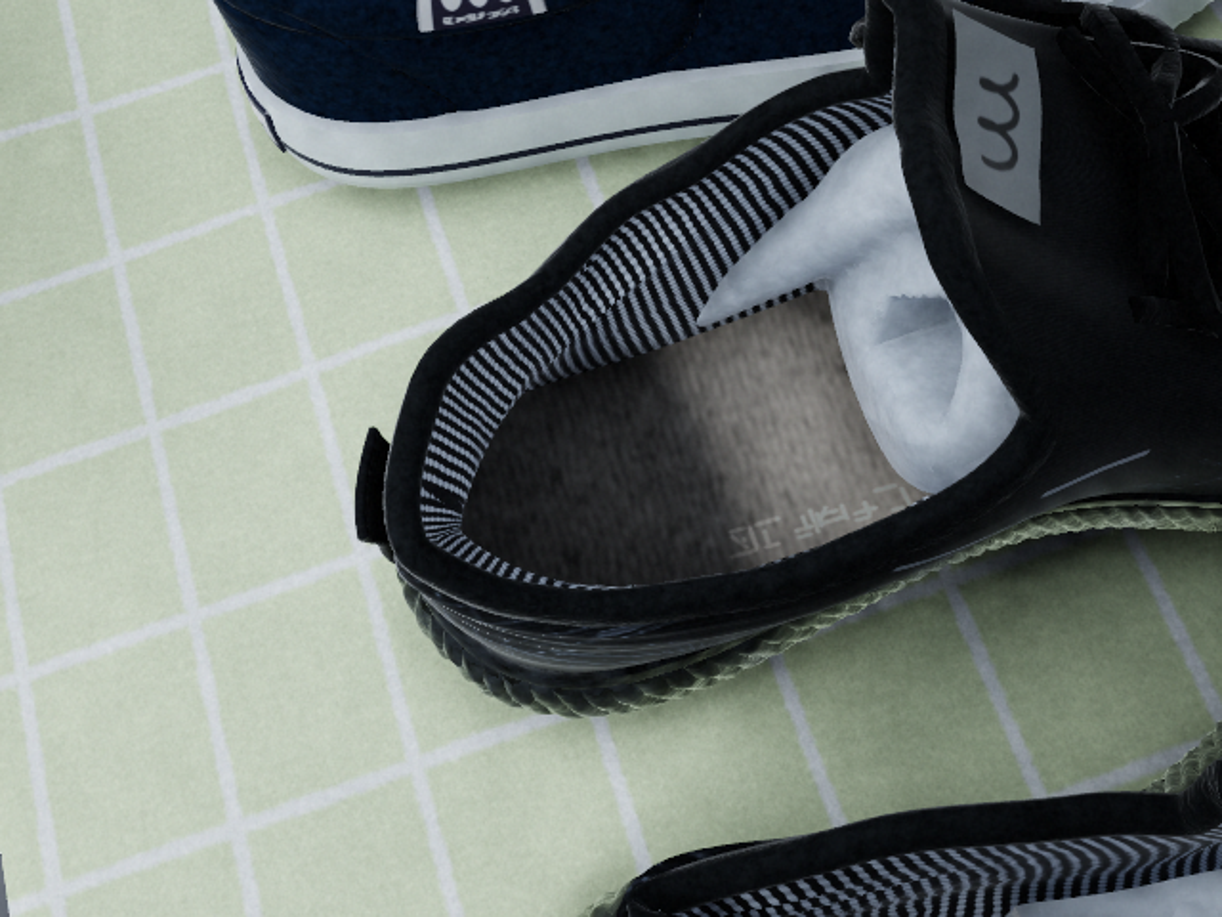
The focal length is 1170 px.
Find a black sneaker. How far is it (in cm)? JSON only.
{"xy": [963, 276], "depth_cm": 14.5}
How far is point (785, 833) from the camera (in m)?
0.234
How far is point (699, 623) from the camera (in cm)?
18.4
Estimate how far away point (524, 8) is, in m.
0.238
